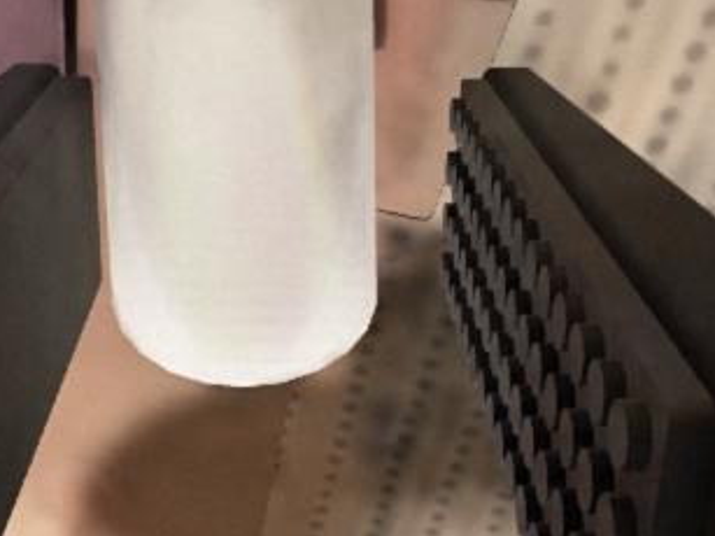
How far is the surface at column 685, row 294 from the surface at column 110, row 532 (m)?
0.158 meters.
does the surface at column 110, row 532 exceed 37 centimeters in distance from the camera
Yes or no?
No.
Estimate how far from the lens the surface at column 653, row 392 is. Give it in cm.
5.1 centimeters.
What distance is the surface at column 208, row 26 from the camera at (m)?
0.087 meters.
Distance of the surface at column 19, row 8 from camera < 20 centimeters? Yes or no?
Yes.
